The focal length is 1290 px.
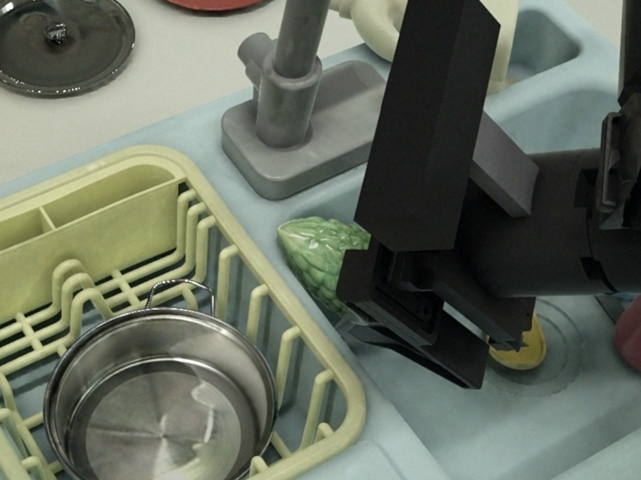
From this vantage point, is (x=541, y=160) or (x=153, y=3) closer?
(x=541, y=160)

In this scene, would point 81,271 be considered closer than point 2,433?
No

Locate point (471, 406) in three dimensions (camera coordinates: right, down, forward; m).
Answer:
(0.071, 0.078, 0.606)

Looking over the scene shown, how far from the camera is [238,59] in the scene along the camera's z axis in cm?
79.4

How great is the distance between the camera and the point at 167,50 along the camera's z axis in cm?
79.5

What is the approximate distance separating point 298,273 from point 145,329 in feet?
0.243

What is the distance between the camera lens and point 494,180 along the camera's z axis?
46.2cm

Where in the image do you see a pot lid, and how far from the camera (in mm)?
(62, 41), 788 mm

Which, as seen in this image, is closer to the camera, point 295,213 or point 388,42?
point 295,213

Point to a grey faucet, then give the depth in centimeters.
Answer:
(338, 105), 61.4 centimeters

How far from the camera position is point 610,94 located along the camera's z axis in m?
0.662

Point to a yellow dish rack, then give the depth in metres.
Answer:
[117, 223], 0.590 metres

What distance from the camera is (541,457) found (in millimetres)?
590

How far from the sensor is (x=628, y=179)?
402 millimetres

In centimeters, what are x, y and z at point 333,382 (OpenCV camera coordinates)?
(0.5, 6.1, 54.7)

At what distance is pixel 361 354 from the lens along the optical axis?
0.619 m

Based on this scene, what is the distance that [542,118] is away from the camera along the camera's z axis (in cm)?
66.4

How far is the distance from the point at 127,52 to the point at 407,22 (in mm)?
357

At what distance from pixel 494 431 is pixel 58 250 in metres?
0.216

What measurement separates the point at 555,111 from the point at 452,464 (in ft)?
0.644
